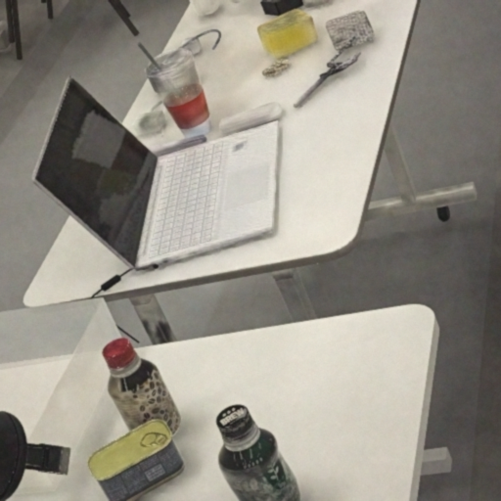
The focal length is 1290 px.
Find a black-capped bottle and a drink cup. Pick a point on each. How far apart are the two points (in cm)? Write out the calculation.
Black-capped bottle: at (260, 462), depth ≈ 130.7 cm
Drink cup: at (187, 107), depth ≈ 239.7 cm
Offset across the image ≈ 49.9 cm
Depth offset = 239.7 - 130.7 = 109.0 cm
Distance = √(offset across the image² + depth offset²) = √(49.9² + 109.0²) = 119.9 cm
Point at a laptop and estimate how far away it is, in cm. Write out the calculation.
Pixel: (151, 196)
Opposite edges: (38, 159), (273, 210)
Size in pixels = √((273 - 38)² + (210 - 159)²) = 240 px
True size ≈ 38.9 cm
Depth = focal length · true size / size in pixels = 1290 · 38.9 / 240 = 209.1 cm
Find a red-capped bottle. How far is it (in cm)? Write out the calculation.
Pixel: (127, 387)
Opposite edges: (119, 412), (167, 387)
Size in pixels = √((167 - 119)² + (412 - 387)²) = 54 px
True size ≈ 6.4 cm
Depth = focal length · true size / size in pixels = 1290 · 6.4 / 54 = 152.9 cm
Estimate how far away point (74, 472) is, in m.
1.552
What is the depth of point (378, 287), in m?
3.041
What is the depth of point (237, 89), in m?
2.558
